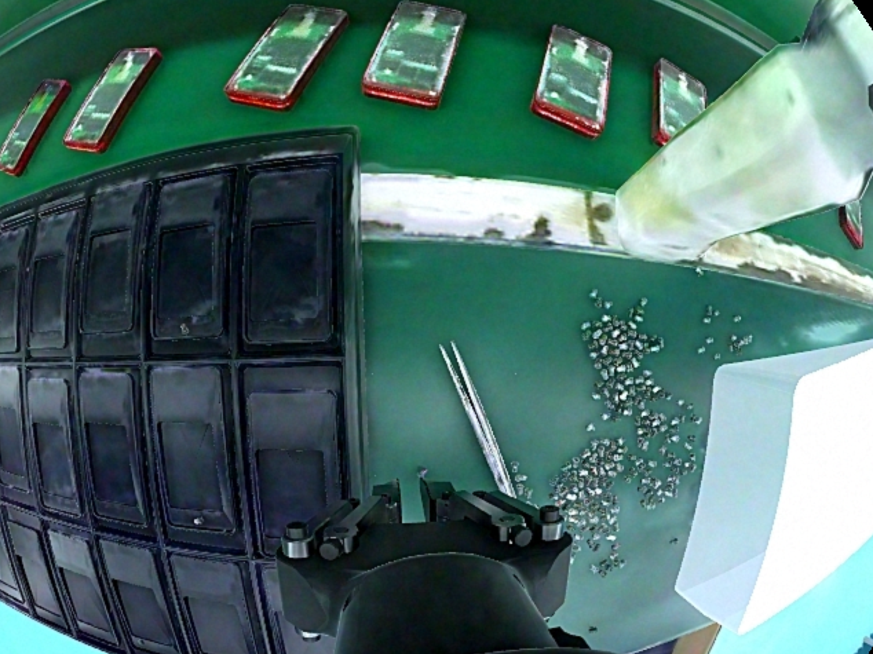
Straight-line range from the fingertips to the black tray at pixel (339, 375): 76mm.
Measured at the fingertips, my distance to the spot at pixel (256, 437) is 95mm.
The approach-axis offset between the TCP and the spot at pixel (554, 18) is 27mm.
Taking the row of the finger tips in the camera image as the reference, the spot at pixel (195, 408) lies above it.
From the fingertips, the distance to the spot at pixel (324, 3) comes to 414mm.
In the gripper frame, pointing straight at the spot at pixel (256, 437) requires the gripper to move up.
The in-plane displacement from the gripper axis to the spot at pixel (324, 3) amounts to 73mm left and 406mm up.
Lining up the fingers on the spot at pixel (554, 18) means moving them 152mm right and 404mm up.
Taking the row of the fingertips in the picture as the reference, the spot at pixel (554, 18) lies above it.
